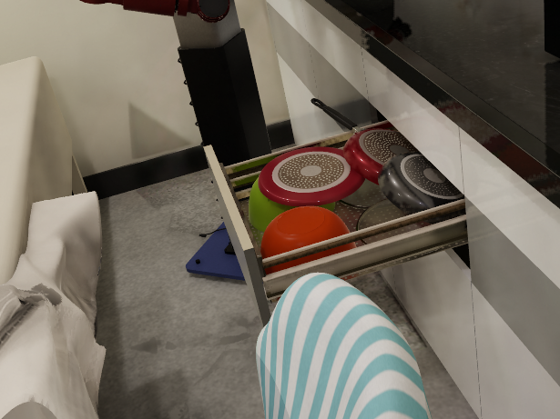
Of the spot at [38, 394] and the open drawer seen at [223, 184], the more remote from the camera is the open drawer seen at [223, 184].
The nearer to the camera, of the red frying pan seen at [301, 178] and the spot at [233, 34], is the red frying pan seen at [301, 178].
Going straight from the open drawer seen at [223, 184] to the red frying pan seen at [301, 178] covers 20cm.
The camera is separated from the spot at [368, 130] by 191cm.
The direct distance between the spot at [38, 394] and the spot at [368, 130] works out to 107cm.
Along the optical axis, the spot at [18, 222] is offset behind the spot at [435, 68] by 22cm.
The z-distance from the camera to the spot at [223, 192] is 169cm.
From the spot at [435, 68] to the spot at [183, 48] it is 101cm.
